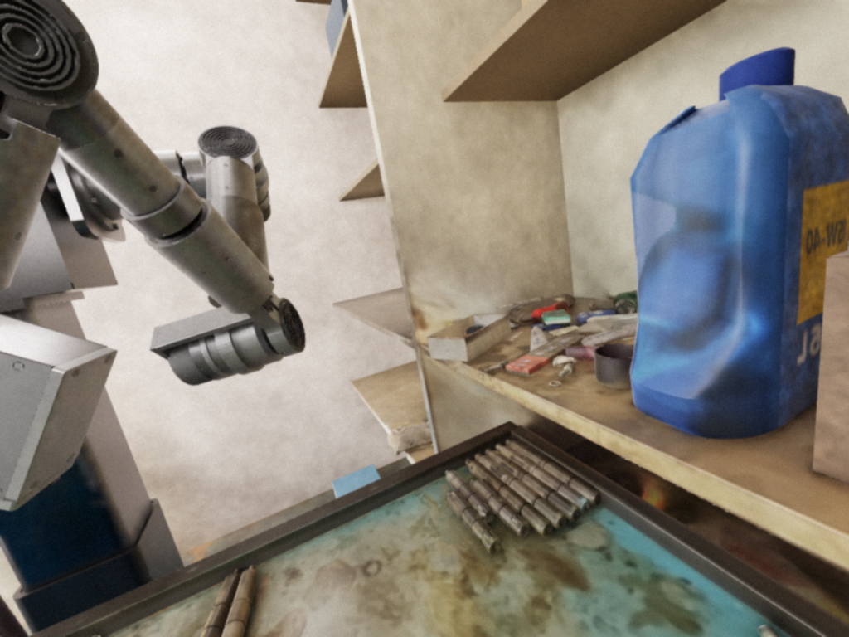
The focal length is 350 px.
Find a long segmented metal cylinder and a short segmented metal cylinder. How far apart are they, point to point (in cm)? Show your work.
Long segmented metal cylinder: at (559, 471), depth: about 42.3 cm
Short segmented metal cylinder: at (485, 533), depth: about 35.6 cm
Offset in the image plane: about 10.8 cm
Depth offset = 42.3 - 35.6 = 6.7 cm
Distance = sqrt(offset in the image plane^2 + depth offset^2) = sqrt(10.8^2 + 6.7^2) = 12.7 cm
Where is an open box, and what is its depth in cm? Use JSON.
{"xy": [488, 337], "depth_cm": 61.5}
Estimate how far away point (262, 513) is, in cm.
168.1
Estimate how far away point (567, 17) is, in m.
0.476
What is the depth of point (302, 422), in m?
1.707
